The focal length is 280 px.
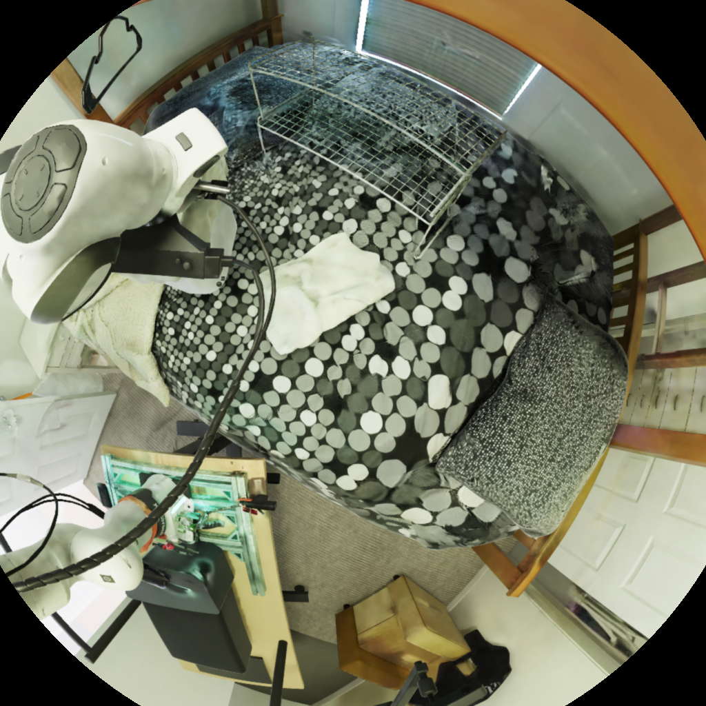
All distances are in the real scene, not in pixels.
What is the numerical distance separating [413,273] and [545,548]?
0.92m

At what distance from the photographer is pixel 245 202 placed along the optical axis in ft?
2.27

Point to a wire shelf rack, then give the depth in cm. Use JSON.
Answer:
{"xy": [467, 174], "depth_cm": 40.4}

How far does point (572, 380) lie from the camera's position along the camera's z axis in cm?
59.3

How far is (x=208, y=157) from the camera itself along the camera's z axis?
0.632 ft

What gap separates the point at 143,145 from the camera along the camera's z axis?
0.12 metres

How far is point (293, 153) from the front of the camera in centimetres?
72.2

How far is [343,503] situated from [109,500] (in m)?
0.76

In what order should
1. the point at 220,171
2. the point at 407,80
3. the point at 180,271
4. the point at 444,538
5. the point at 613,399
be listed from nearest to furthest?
the point at 180,271, the point at 220,171, the point at 613,399, the point at 444,538, the point at 407,80

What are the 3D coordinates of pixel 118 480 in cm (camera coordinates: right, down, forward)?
(-73.1, 39.9, 60.9)

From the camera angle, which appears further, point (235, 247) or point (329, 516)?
point (329, 516)

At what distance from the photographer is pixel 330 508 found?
1.39m

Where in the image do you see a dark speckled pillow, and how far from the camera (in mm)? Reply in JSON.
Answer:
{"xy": [518, 429], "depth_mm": 597}

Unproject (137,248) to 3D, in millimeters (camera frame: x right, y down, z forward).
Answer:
(-232, -113, 230)

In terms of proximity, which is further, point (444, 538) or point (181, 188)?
point (444, 538)

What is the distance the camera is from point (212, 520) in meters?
0.65

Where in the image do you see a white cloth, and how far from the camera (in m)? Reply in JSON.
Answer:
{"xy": [340, 283], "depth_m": 0.677}

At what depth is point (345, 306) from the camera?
673mm

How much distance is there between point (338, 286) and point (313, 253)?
0.11 m

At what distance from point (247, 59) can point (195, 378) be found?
118.4 centimetres
